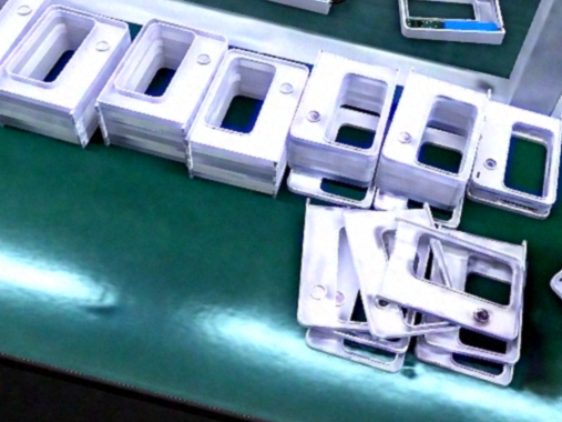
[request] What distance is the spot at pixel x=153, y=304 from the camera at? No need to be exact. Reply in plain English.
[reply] About 0.47 m from the camera.
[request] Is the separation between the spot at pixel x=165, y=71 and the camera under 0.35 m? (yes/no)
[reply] no
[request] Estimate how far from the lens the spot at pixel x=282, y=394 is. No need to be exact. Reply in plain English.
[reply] The camera is 0.44 m from the spot at pixel x=282, y=394.
